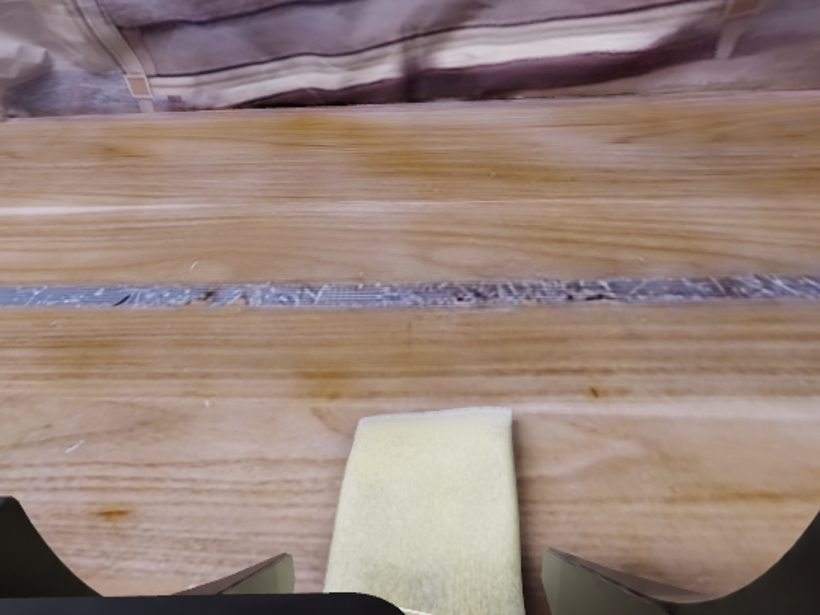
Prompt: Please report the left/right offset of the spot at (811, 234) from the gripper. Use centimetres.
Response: Close to 26.8 cm to the right.

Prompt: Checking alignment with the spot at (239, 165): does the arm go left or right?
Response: Left, as far as I can tell.

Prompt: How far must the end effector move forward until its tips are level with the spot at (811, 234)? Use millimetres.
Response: 205 mm along the approach axis.

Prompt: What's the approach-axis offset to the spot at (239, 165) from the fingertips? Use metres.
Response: About 0.335 m, forward only.

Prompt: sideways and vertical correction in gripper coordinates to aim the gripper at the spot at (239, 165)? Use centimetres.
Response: Move 15.2 cm to the left and 7.3 cm up.

